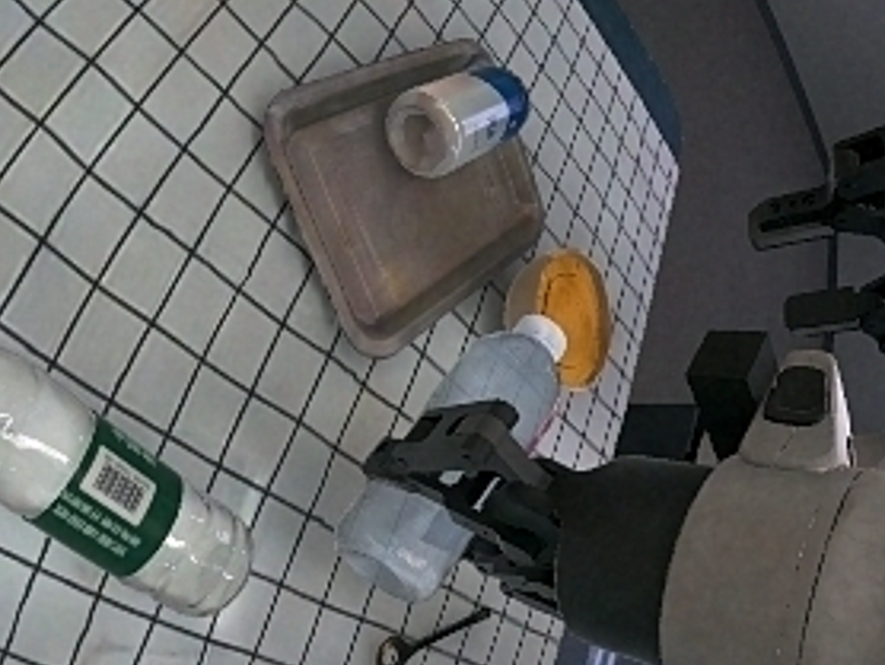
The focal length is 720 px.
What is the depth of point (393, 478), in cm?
31.7
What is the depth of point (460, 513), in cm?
28.2
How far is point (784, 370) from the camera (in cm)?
24.6
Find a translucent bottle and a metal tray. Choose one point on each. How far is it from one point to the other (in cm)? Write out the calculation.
Translucent bottle: pixel (409, 536), depth ≈ 30.5 cm
Metal tray: pixel (361, 237), depth ≈ 46.6 cm
Offset across the image ≈ 17.0 cm
Depth offset = 46.6 − 30.5 = 16.1 cm
Distance = √(offset across the image² + depth offset²) = √(17.0² + 16.1²) = 23.4 cm
